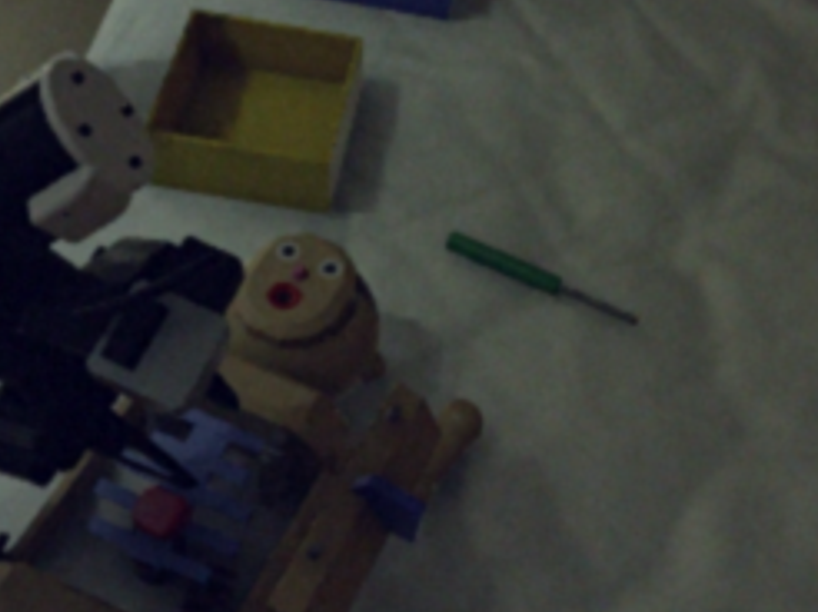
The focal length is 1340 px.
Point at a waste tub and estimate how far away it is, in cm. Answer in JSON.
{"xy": [264, 81], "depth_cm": 102.3}
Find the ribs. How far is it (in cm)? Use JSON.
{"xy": [157, 510], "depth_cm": 71.9}
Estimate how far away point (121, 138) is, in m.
0.52
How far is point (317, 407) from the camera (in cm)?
76.4
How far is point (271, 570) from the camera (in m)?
0.73
